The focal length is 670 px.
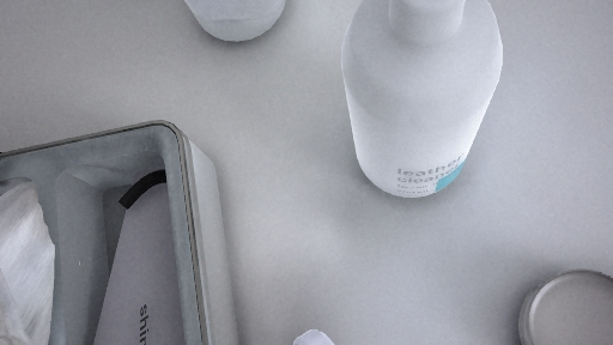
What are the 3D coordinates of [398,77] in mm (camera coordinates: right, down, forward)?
(32, -33, 234)

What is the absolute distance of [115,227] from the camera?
38.8 cm

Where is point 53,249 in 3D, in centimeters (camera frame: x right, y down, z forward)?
(-12.7, 3.9, 33.8)

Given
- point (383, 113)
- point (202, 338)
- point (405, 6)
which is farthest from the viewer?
point (202, 338)

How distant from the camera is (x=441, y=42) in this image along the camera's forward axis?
224 millimetres

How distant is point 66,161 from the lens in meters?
0.351

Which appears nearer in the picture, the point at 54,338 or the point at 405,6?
the point at 405,6

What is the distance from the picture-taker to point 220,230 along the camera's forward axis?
0.381 m

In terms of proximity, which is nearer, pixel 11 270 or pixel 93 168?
pixel 11 270

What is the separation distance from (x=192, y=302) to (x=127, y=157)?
8.9cm

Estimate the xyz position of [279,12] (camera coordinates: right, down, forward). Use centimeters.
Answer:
(-1.6, -9.8, 41.2)

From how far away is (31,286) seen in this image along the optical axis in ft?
1.063

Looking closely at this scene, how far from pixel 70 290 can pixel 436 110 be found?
8.30 inches

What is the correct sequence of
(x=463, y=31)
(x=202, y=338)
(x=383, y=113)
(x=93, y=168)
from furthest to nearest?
1. (x=93, y=168)
2. (x=202, y=338)
3. (x=383, y=113)
4. (x=463, y=31)

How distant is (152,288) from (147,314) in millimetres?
14

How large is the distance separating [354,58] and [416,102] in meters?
0.028

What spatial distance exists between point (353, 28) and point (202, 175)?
15.2cm

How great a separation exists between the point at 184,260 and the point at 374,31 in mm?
155

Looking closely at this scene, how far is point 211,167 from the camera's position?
38.9 centimetres

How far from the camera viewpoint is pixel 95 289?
364mm

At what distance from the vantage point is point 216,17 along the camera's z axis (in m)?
0.386

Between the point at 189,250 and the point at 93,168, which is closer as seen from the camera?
the point at 189,250

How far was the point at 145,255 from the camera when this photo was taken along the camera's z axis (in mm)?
353
